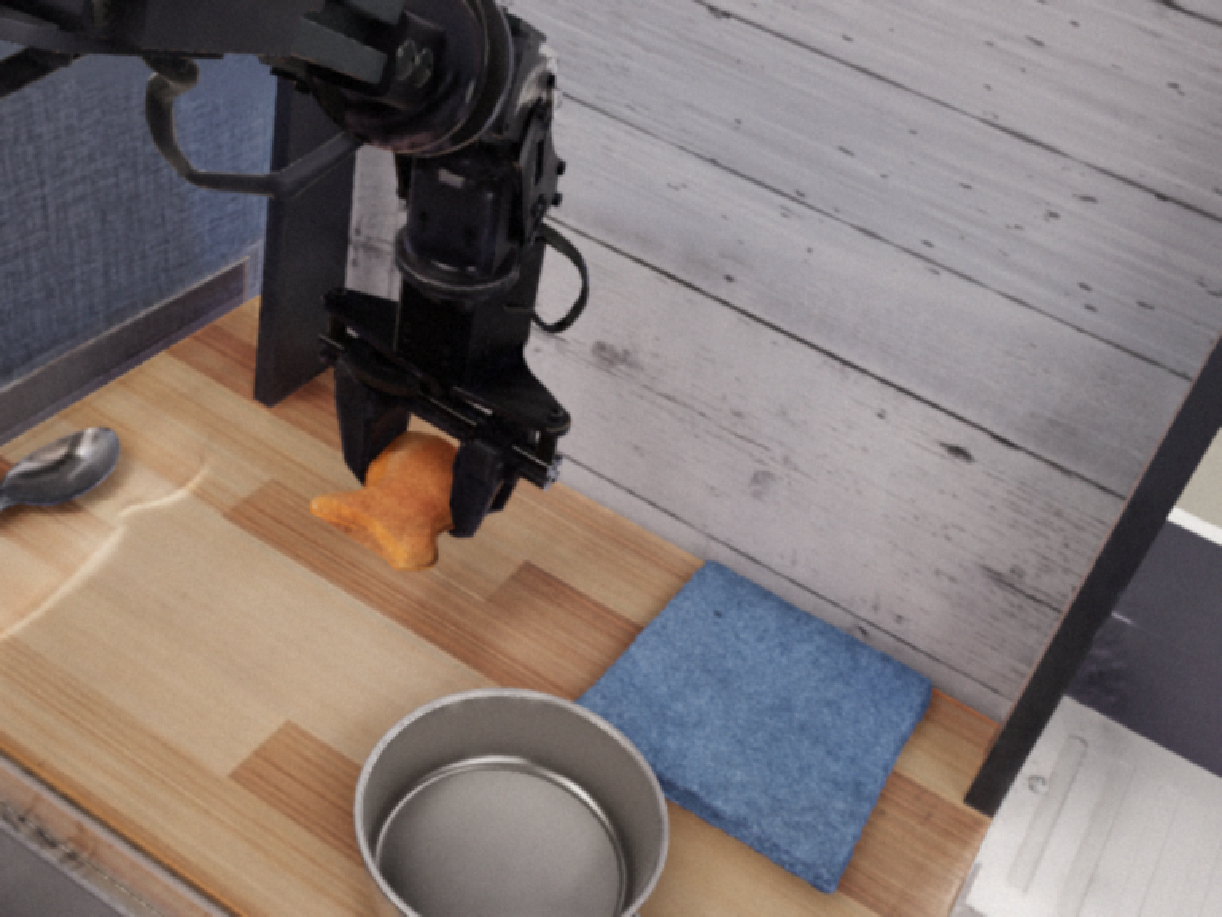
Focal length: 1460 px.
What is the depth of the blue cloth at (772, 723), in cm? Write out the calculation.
Real span ≈ 10.6 cm
Edge pixels: (635, 641), (881, 789)
Span in the image = sqrt((881 - 635)^2 + (789 - 641)^2) = 287 px
Depth = focal length * real span / span in the image = 1460 * 10.6 / 287 = 53.9 cm
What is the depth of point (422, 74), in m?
0.335
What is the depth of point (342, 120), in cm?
35.4
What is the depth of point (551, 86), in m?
0.425
